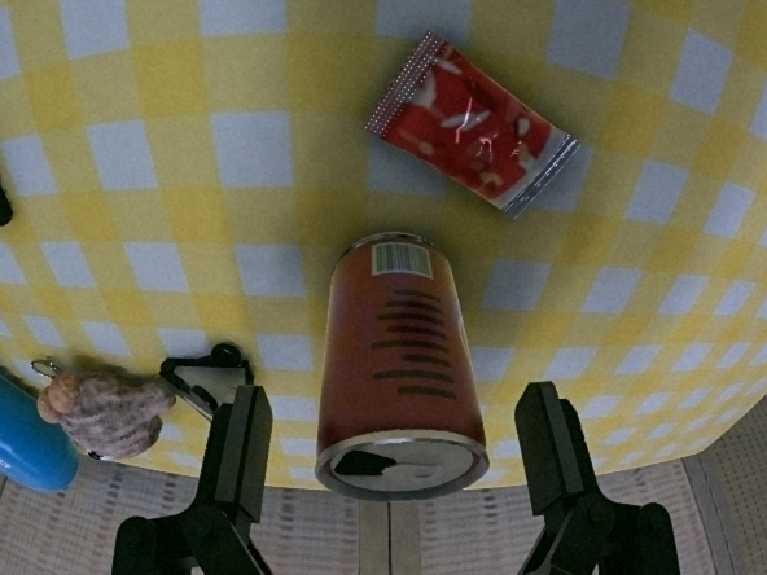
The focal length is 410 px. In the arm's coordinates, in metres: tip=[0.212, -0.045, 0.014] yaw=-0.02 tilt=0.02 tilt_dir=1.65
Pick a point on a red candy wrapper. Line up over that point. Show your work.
Red candy wrapper: at (439, 123)
Spot straight below the gripper: (390, 272)
Offset right in the picture: about 0.012 m
Offset up in the picture: about 0.068 m
Picture right, in the arm's axes = (cos(yaw), sin(yaw)) = (cos(-0.02), sin(-0.02)) = (1.000, -0.020)
Picture up, in the arm's axes = (-sin(yaw), cos(yaw)) = (0.020, 1.000)
Move = offset right * picture right + offset up * picture up = 0.012 * (1.000, -0.020) + 0.068 * (0.020, 1.000) = (0.013, 0.068) m
Target = tip + move = (0.212, -0.045) + (0.013, 0.068) = (0.225, 0.023) m
Length of the move = sqrt(0.013^2 + 0.068^2) = 0.069 m
Lined up already (within 0.02 m)? 0.069 >= 0.02, so no
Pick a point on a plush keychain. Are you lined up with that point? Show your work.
Plush keychain: at (113, 422)
Spot straight below the gripper: (390, 272)
Offset right in the picture: about -0.160 m
Offset up in the picture: about -0.088 m
Picture right, in the arm's axes = (cos(yaw), sin(yaw)) = (cos(-0.02), sin(-0.02)) = (1.000, -0.020)
Picture up, in the arm's axes = (-sin(yaw), cos(yaw)) = (0.020, 1.000)
Move = offset right * picture right + offset up * picture up = -0.160 * (1.000, -0.020) + (-0.088) * (0.020, 1.000) = (-0.162, -0.085) m
Target = tip + move = (0.212, -0.045) + (-0.162, -0.085) = (0.050, -0.130) m
Length of the move = sqrt((-0.162)^2 + (-0.085)^2) = 0.183 m
Lined up (within 0.02 m)? 0.183 >= 0.02, so no
